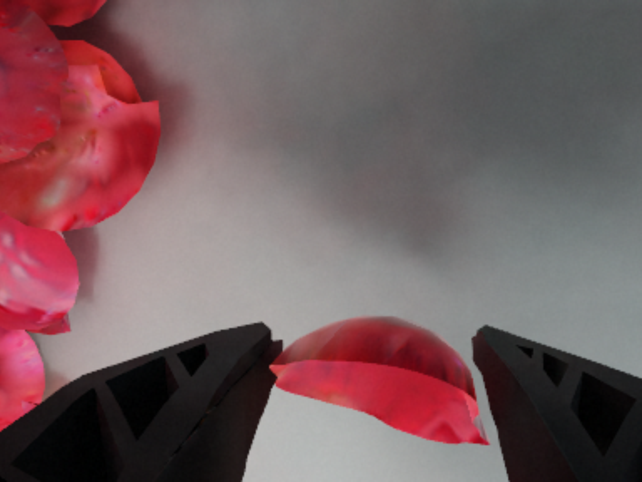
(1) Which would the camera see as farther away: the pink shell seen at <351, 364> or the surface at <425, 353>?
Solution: The pink shell seen at <351, 364>.
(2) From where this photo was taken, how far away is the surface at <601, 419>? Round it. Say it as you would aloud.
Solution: Nine centimetres.
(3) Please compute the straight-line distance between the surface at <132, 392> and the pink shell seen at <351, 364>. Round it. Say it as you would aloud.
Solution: Four centimetres.
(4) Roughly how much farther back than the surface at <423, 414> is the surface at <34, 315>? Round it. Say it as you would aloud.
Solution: Six centimetres.
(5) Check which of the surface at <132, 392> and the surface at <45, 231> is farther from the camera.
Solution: The surface at <45, 231>.
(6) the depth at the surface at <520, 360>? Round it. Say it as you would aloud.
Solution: Ten centimetres.
